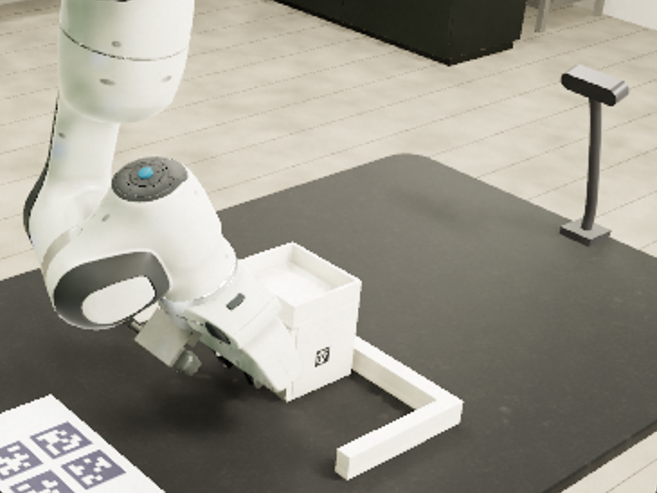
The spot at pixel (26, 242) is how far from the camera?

The spot at pixel (26, 242) sits 3.18 m from the camera.

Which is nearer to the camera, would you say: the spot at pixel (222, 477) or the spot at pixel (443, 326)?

Between the spot at pixel (222, 477) and the spot at pixel (443, 326), the lens is nearest to the spot at pixel (222, 477).

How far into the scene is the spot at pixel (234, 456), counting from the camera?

The spot at pixel (234, 456) appears at a camera distance of 1.24 m.

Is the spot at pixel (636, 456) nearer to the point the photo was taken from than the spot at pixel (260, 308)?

No

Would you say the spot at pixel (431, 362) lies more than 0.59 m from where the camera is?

Yes

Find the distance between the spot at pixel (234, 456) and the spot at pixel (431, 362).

The vector from the spot at pixel (234, 456) to the spot at pixel (431, 362) has a length of 0.30 m.

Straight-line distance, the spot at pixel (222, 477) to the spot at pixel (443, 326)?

Between the spot at pixel (222, 477) and the spot at pixel (443, 326), the distance is 0.41 m.

